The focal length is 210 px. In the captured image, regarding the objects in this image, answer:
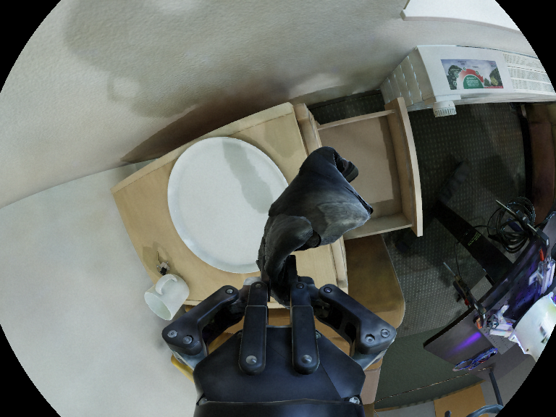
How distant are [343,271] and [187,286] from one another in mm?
397

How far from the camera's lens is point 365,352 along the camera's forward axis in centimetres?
8.3

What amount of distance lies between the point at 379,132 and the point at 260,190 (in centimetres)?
43.0

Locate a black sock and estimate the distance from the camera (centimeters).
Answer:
(302,208), 13.9 centimeters

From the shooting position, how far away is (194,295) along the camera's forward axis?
502 mm

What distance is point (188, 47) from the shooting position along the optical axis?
0.191m

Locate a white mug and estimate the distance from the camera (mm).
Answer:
[174, 297], 426 mm

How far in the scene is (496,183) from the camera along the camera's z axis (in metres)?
0.738

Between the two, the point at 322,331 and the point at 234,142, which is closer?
the point at 234,142

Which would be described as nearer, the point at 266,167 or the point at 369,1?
the point at 369,1

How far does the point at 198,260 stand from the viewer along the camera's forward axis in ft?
1.471

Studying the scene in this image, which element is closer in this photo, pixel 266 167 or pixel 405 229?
pixel 266 167

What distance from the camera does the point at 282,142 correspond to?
31.6cm

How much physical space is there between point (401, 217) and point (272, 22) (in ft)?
2.001

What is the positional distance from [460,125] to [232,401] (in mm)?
1292

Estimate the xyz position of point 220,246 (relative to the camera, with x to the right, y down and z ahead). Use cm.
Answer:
(-11.7, 7.7, 40.7)

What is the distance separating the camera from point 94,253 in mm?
506

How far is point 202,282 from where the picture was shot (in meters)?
0.472

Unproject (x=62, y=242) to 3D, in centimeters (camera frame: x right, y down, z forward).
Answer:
(-68.1, 10.9, 39.4)
